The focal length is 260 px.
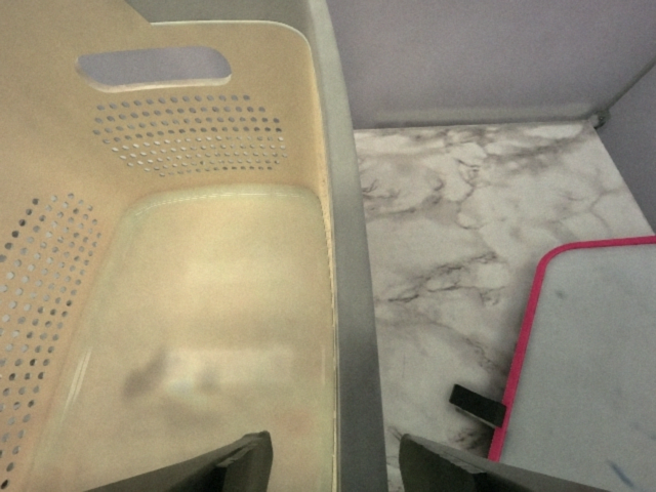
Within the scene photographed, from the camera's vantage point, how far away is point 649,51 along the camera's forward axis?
0.304m

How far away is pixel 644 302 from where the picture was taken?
171 millimetres

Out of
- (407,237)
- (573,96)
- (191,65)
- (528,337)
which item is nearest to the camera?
(528,337)

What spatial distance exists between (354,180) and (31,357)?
30.6cm

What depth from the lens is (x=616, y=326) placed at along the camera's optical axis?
0.175 metres

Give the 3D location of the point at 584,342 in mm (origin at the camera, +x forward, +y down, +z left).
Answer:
(182, 68, -180)

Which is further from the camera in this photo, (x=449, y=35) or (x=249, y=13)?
(x=449, y=35)

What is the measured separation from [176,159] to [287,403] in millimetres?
266

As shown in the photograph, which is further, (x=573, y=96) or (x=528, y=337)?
(x=573, y=96)

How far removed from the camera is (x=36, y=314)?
219mm

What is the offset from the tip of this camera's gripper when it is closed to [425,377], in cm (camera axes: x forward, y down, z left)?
(14.8, 5.9, -8.4)

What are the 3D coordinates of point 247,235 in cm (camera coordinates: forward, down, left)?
(29.7, -1.2, 9.2)

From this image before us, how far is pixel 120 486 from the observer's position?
0.118 feet

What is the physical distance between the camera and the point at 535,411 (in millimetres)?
180

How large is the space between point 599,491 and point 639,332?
209 mm

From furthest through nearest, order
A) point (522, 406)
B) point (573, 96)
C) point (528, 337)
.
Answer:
point (573, 96) > point (528, 337) > point (522, 406)

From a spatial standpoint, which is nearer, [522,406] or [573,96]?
[522,406]

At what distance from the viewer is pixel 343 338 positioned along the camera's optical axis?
61 millimetres

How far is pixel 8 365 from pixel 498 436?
1.212 ft

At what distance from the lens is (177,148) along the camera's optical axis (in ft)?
0.864

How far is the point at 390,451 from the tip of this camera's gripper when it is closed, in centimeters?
17.4

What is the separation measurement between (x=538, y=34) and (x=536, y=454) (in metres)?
0.402

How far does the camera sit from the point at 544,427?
17.1 centimetres

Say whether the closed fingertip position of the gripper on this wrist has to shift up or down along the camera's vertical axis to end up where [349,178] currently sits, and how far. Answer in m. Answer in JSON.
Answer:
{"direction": "up", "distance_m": 0.079}

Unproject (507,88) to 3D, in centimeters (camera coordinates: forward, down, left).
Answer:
(34.6, -21.0, -24.0)

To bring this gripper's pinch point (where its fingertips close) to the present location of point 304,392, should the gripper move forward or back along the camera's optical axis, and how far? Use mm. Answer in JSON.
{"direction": "forward", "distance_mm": 146}
